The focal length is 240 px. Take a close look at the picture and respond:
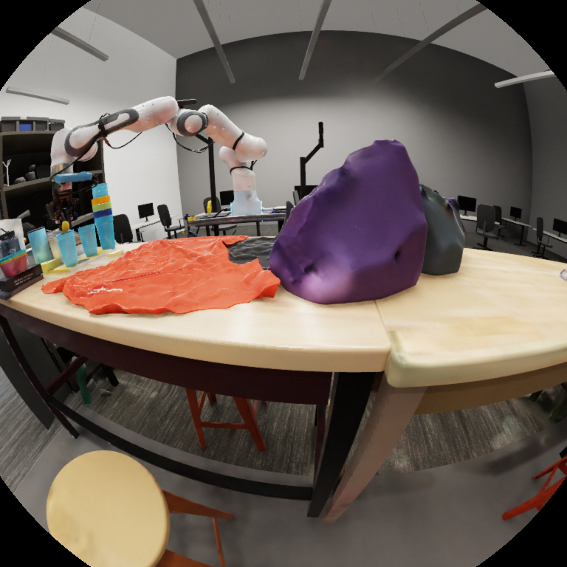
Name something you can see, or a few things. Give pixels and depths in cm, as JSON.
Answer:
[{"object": "purple cloth", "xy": [356, 228], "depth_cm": 34.2}, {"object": "stool", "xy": [247, 418], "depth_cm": 90.6}, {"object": "teal tumbler", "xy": [43, 250], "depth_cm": 60.4}, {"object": "light blue cup", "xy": [63, 241], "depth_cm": 53.8}, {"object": "yellow book", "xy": [81, 260], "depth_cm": 64.3}]

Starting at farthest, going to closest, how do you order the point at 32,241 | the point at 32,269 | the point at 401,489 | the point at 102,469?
1. the point at 401,489
2. the point at 32,241
3. the point at 32,269
4. the point at 102,469

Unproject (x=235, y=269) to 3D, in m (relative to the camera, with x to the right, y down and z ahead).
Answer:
(-0.099, -0.029, 0.486)

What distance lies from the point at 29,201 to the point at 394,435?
97.74 inches

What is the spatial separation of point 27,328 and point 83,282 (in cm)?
35.1

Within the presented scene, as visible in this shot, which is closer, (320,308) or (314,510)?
(320,308)

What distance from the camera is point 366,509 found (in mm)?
643

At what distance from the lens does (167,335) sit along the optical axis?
0.279 meters

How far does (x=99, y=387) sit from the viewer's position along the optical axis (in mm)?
1295

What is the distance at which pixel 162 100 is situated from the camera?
22.37 inches

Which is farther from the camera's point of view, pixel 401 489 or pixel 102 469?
pixel 401 489

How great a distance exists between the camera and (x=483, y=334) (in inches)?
9.28

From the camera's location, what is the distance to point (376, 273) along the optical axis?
1.063 ft

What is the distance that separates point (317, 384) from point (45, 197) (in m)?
2.388

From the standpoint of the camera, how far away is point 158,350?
0.292 metres

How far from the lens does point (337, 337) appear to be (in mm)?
266

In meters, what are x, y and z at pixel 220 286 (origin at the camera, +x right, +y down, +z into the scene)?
(-0.112, 0.006, 0.410)

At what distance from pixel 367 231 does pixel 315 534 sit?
1124 millimetres
